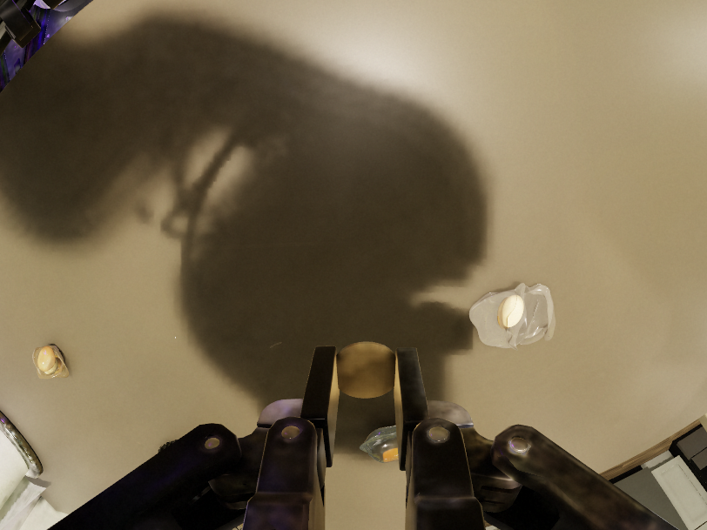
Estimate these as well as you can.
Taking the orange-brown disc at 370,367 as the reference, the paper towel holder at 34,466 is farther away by 234 mm.
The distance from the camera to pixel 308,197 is 217 mm.
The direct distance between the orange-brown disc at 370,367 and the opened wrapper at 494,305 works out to 141 mm.
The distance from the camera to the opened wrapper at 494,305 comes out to 221 mm.
